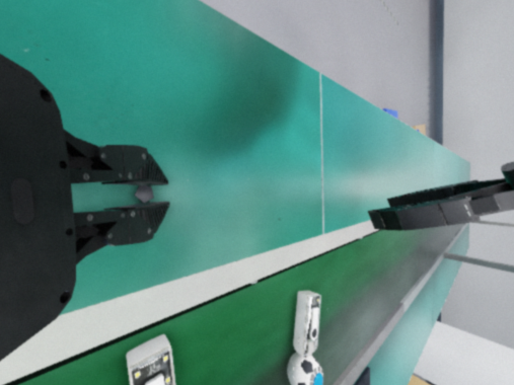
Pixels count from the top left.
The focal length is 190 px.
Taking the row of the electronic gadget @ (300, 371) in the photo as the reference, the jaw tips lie above it.
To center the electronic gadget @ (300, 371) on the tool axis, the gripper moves 19.8cm right and 31.9cm down.
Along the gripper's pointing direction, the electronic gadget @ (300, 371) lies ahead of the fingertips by 12.4cm.
